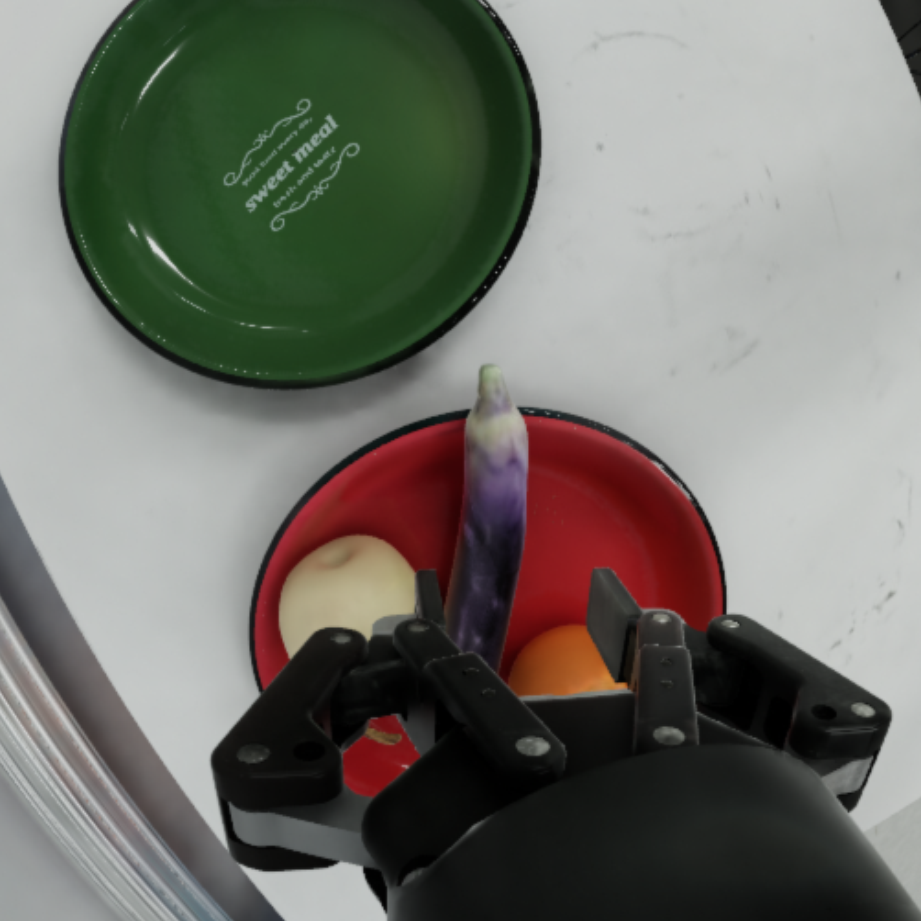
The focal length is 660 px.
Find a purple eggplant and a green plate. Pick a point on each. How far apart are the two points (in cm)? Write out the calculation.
Purple eggplant: at (498, 551), depth ≈ 27.6 cm
Green plate: at (323, 210), depth ≈ 29.5 cm
Offset in the image plane ≈ 17.4 cm
Depth offset = 29.5 - 27.6 = 1.9 cm
Total distance = √(offset in the image plane² + depth offset²) = √(17.4² + 1.9²) = 17.5 cm
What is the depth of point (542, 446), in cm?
30.7
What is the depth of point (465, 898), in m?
0.065
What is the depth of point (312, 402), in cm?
32.1
